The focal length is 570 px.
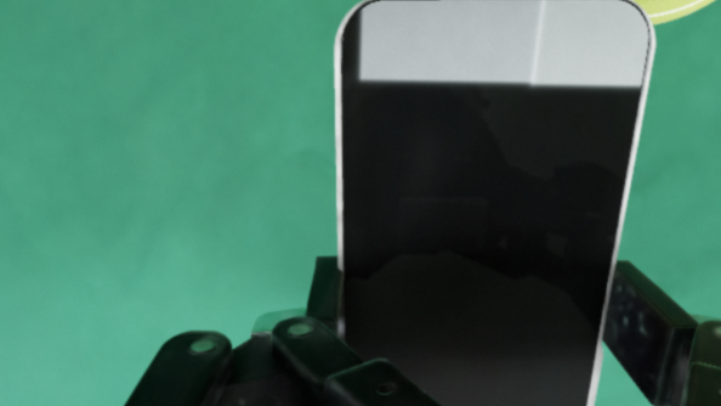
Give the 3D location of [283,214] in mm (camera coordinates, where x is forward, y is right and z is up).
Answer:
(285, -39, -6)

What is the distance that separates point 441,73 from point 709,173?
20.7cm

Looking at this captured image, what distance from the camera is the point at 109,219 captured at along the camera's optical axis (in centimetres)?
28.6

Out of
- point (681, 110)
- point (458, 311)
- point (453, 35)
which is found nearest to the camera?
point (453, 35)

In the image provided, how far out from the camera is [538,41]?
0.130 metres

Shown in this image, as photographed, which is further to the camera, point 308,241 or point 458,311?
point 308,241

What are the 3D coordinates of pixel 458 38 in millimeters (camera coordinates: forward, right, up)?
(129, 22, 37)

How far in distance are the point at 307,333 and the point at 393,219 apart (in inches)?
1.66

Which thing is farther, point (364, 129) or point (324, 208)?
point (324, 208)

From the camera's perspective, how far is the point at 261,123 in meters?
0.269

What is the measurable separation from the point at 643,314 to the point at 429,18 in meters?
0.085

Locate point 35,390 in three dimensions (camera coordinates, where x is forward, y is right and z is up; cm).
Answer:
(31.9, -18.4, -10.7)

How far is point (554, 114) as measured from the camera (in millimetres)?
135

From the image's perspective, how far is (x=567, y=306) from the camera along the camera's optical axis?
0.152 metres

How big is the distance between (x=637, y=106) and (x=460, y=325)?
0.229 ft

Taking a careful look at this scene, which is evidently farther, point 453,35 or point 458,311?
point 458,311

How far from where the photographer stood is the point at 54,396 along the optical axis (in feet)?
1.051

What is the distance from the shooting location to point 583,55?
5.16 inches

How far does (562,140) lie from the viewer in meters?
0.137

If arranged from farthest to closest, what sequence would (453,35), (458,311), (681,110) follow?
(681,110) > (458,311) > (453,35)

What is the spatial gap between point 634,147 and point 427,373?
79 mm

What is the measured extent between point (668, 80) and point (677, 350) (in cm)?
17.9

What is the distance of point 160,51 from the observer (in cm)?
25.9
